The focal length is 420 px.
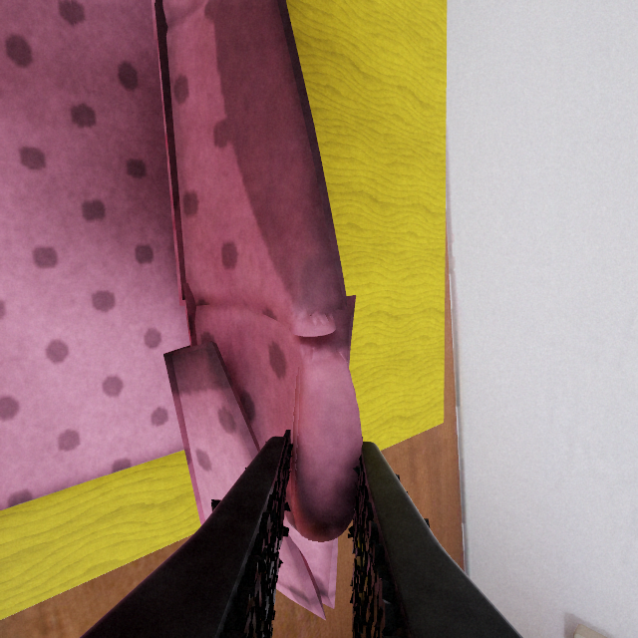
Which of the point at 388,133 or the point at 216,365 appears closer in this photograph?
the point at 216,365

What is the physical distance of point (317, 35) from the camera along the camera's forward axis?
24.4 centimetres

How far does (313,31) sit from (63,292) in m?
0.20

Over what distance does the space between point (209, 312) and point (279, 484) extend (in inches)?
3.08

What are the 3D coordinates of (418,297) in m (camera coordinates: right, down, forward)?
(0.077, -0.017, 0.326)

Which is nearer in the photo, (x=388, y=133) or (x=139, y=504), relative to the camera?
(x=139, y=504)

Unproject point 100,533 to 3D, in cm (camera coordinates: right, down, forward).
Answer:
(-9.4, 9.3, 18.1)

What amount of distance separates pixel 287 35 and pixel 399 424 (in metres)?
0.27

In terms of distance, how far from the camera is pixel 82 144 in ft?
0.54

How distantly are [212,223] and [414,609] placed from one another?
4.54 inches

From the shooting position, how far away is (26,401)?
156 mm

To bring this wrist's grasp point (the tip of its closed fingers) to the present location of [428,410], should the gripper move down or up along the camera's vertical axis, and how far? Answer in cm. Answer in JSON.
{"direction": "down", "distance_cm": 4.6}

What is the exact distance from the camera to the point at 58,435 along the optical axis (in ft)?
0.54

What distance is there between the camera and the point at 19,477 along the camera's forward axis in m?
0.16

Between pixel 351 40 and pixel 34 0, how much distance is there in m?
0.18

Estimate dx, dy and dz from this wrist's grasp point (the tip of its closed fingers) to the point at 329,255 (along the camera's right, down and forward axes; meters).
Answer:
(0.002, -0.044, 0.005)

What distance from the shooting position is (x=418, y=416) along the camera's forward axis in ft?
1.10

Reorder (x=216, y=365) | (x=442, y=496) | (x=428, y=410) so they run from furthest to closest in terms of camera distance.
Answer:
(x=442, y=496), (x=428, y=410), (x=216, y=365)

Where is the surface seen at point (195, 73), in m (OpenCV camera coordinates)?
(-0.038, -0.076, 0.129)

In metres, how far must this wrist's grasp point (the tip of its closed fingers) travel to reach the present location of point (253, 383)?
0.04

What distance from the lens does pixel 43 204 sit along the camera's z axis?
0.16 metres

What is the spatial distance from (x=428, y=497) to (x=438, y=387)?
0.719 feet

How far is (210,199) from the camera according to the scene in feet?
0.43

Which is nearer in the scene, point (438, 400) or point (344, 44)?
point (344, 44)

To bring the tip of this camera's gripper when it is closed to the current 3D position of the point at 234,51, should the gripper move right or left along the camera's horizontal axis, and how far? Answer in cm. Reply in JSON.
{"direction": "left", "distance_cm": 2.4}

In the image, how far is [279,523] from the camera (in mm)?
82

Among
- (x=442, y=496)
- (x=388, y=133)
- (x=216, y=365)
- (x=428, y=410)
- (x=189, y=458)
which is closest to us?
(x=216, y=365)
